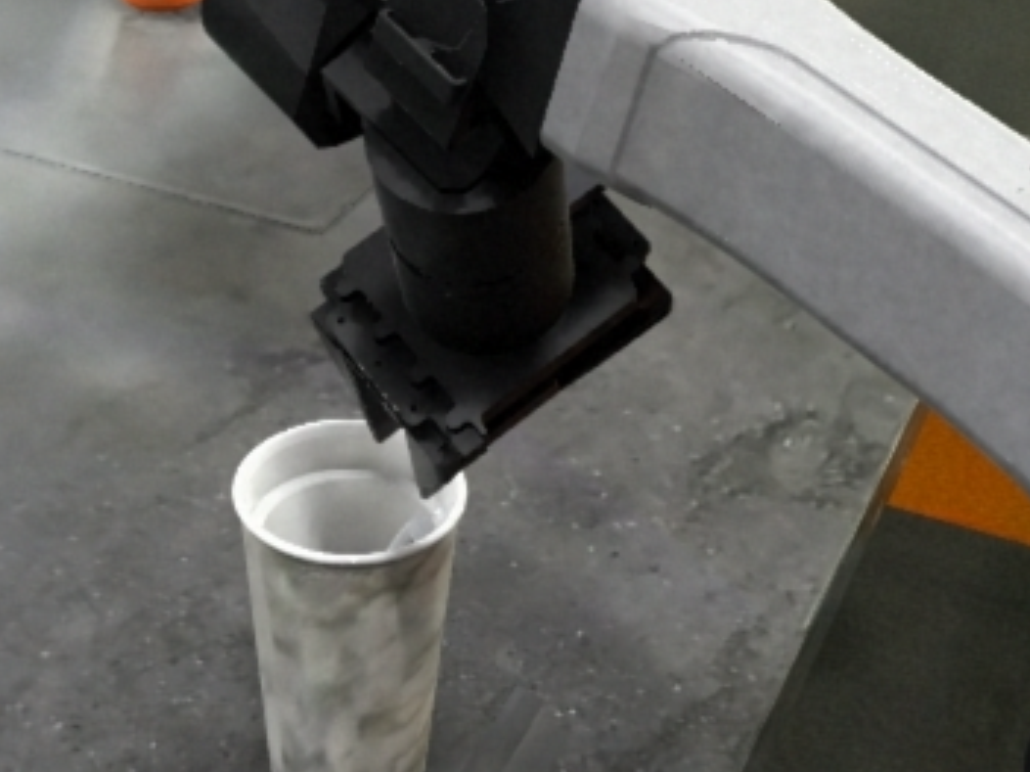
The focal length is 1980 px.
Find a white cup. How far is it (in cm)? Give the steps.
Location: (312, 629)
Edge pixels: (253, 620), (446, 620)
Size in pixels = 446 - 253 = 193 px
True size ≈ 7.6 cm
Distance from the camera = focal length · true size / size in pixels = 1980 · 7.6 / 193 = 78.0 cm
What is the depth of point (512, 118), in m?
0.51
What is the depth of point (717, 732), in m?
0.86
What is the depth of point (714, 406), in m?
1.09
